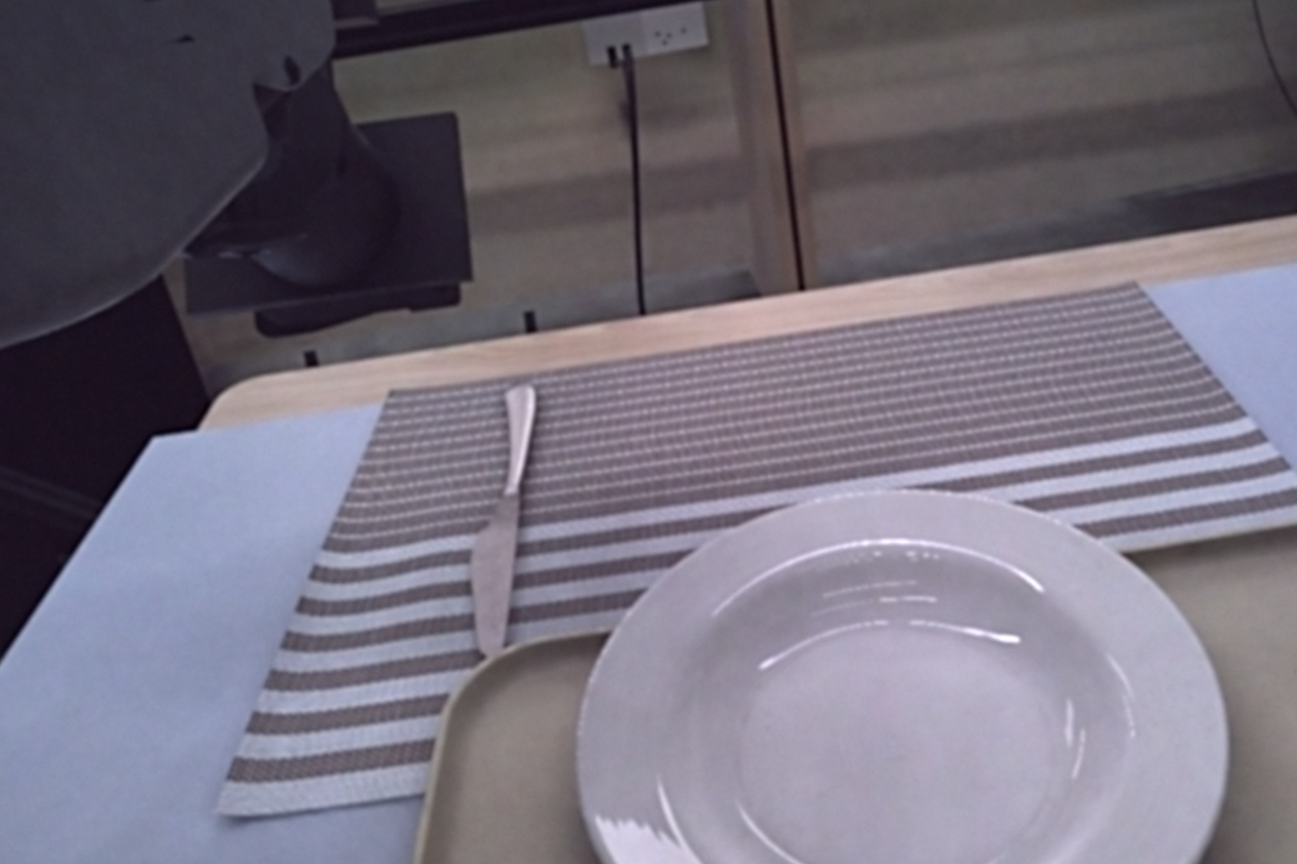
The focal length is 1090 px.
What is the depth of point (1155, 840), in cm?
30.7
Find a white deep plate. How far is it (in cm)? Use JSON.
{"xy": [748, 740], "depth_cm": 38.4}
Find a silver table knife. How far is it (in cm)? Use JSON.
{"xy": [492, 548], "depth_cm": 50.5}
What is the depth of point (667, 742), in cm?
36.6
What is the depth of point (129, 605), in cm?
51.5
